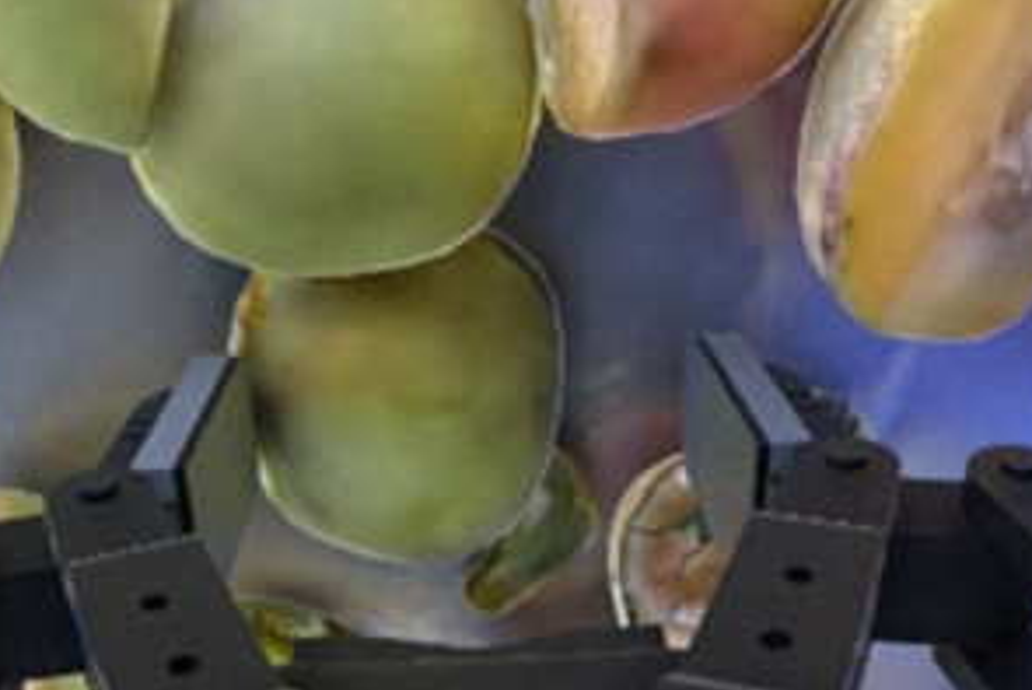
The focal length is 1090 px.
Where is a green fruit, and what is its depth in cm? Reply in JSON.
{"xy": [365, 366], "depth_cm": 14.5}
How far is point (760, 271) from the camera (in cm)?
16.4
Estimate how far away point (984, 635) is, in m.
0.10
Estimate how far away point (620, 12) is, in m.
0.11
